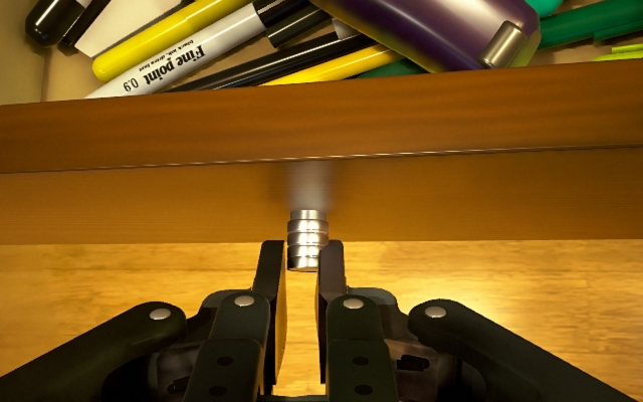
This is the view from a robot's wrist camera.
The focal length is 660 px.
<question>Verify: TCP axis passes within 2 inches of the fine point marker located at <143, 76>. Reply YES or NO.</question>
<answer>NO</answer>
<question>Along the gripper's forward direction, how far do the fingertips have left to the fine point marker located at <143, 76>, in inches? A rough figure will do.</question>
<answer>3</answer>
